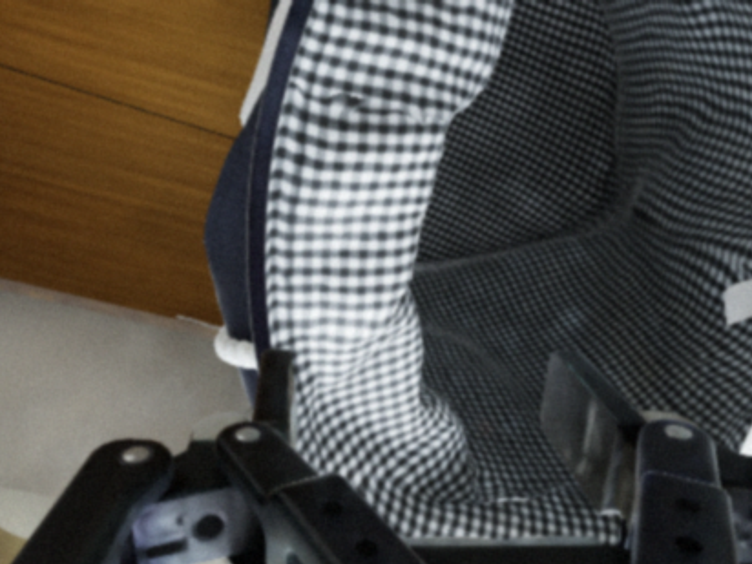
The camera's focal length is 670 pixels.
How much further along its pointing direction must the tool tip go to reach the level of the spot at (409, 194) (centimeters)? 9.8
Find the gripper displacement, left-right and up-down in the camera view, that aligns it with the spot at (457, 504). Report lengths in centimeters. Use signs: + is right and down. (+5.0, +13.6)
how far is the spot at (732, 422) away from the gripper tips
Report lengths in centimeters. 29.2
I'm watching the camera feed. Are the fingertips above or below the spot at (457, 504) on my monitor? above
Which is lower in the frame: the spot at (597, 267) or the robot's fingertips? the robot's fingertips
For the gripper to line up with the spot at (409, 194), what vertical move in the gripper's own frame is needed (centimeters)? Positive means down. -2.7
